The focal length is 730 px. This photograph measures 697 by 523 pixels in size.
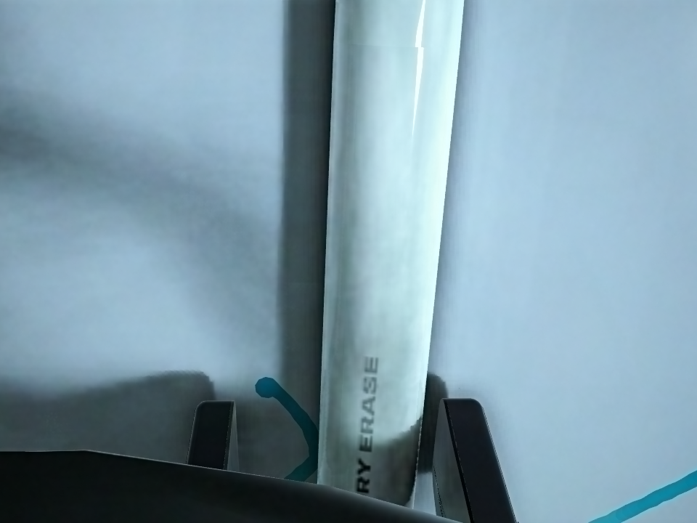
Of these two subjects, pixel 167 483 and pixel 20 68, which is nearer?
pixel 167 483

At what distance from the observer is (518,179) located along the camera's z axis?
0.413 ft

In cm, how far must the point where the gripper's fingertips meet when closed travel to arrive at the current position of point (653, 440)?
6.1

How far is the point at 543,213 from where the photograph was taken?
0.128 meters

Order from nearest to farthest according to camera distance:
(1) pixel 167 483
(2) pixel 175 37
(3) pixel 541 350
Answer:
1. (1) pixel 167 483
2. (2) pixel 175 37
3. (3) pixel 541 350

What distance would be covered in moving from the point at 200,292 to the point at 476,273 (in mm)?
49

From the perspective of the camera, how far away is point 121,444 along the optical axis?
5.52 inches

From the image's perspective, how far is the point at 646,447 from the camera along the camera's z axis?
14.5 centimetres

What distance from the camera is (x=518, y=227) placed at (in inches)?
5.07

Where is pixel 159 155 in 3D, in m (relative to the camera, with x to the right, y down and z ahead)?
(-0.032, -0.018, 0.121)

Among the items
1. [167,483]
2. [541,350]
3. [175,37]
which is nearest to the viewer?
[167,483]

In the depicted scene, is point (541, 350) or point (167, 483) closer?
point (167, 483)

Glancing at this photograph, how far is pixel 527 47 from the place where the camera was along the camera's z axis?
0.119 m

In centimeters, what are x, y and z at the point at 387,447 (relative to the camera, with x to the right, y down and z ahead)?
(0.6, 3.1, 12.3)

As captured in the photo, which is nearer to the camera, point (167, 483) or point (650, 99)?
point (167, 483)

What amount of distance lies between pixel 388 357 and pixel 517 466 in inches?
1.82

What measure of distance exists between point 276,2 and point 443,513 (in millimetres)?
89

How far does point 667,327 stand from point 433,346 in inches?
1.66

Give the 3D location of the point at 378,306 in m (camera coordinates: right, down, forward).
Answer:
(0.005, 0.007, 0.114)

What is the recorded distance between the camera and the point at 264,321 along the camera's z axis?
0.133 m

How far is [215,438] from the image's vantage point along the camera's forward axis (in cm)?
11.9

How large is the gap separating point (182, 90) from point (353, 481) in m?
0.071

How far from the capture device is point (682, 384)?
0.141 meters

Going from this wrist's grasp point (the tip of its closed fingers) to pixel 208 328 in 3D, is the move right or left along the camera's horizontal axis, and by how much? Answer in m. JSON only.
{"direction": "left", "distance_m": 0.023}

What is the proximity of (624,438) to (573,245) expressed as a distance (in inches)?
1.64

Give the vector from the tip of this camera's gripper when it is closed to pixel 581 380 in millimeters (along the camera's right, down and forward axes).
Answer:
(46, -10, 3)
